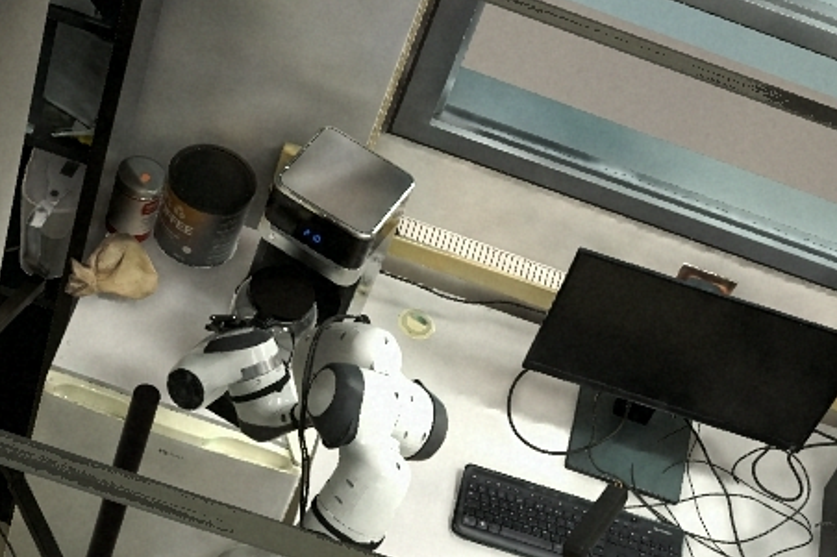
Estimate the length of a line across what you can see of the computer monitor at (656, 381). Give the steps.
Real size ≈ 56.6 cm
Endpoints: (535, 338), (809, 437)
Apparent size = √((809 − 535)² + (437 − 338)²) = 291 px
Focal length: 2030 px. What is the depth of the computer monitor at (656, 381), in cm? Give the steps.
Depth = focal length × real size / apparent size = 2030 × 56.6 / 291 = 394.8 cm
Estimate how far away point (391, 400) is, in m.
2.87
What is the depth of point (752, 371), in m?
3.77
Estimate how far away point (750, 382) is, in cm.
378.9
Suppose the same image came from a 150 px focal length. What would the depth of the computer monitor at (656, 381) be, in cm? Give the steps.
Depth = focal length × real size / apparent size = 150 × 56.6 / 291 = 29.2 cm
